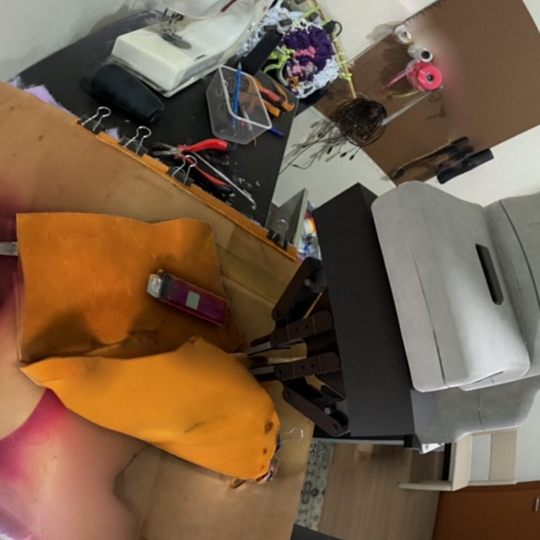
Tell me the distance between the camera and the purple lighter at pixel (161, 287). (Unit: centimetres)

24.3 cm

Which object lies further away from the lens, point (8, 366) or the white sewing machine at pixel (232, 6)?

the white sewing machine at pixel (232, 6)

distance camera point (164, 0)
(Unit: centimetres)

25.9 cm

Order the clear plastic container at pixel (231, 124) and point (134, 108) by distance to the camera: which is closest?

point (134, 108)

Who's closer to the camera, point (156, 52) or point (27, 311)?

point (27, 311)

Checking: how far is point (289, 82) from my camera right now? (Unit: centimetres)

81.4 cm

